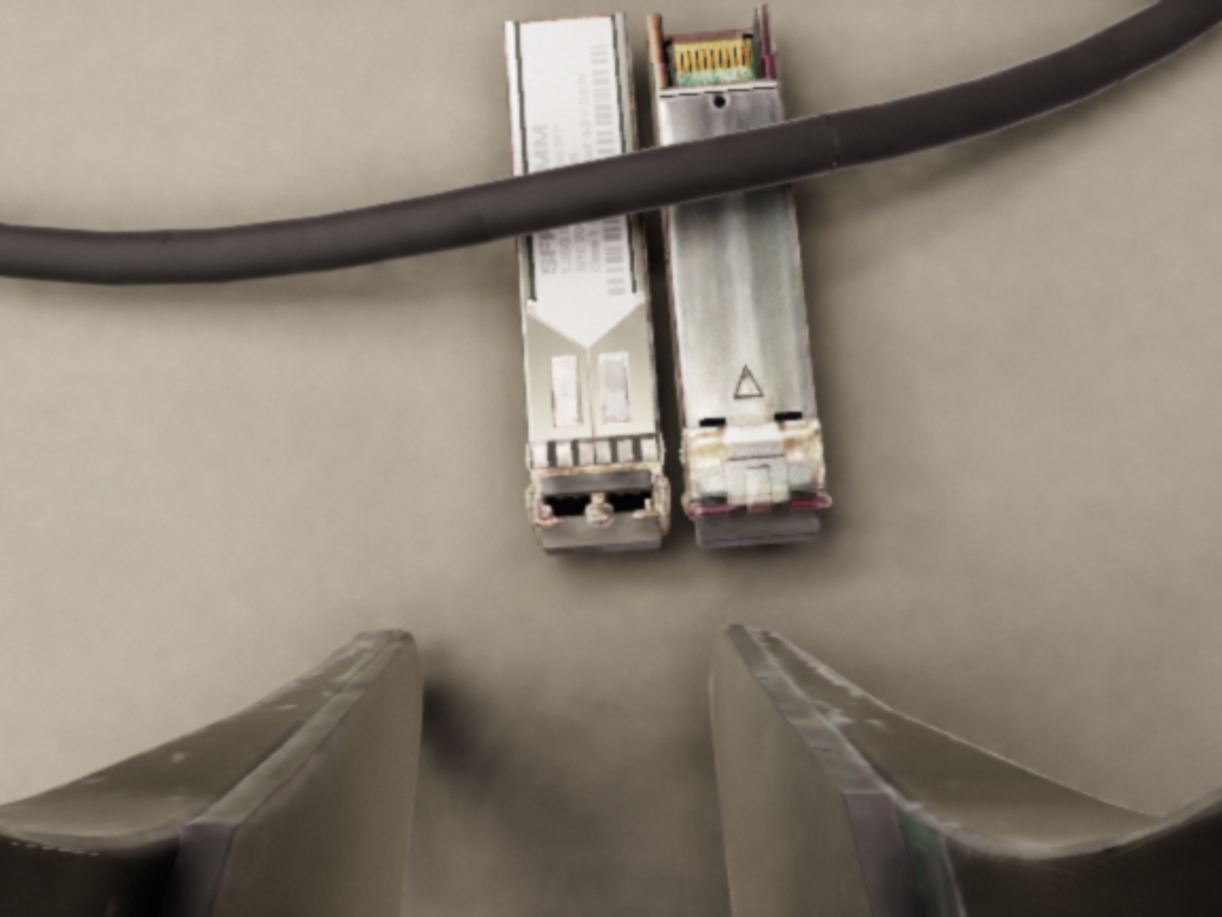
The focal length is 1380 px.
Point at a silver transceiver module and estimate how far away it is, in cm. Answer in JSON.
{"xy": [605, 414], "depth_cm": 14.1}
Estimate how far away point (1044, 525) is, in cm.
14.8
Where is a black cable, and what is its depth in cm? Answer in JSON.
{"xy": [686, 177], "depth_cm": 13.7}
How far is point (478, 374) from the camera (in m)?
0.15
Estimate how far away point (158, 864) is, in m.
0.06
